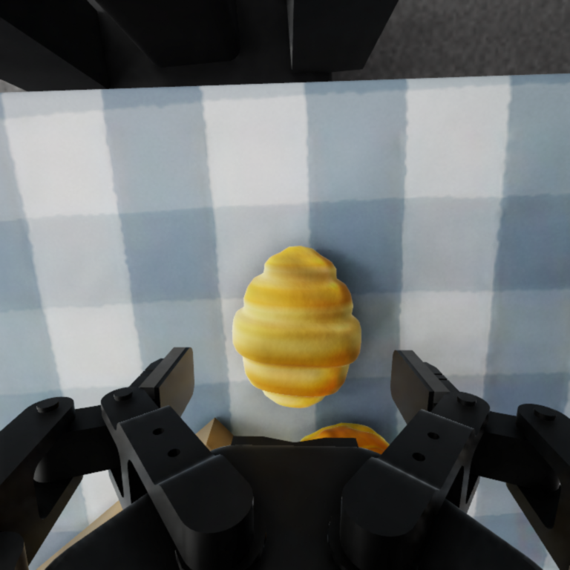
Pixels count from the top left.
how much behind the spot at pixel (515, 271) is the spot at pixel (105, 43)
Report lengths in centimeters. 45.7 centimeters
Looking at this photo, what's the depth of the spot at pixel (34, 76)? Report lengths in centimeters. 57.3 centimeters
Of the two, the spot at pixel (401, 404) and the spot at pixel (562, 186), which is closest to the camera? the spot at pixel (401, 404)
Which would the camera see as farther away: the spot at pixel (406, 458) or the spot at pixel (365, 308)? the spot at pixel (365, 308)
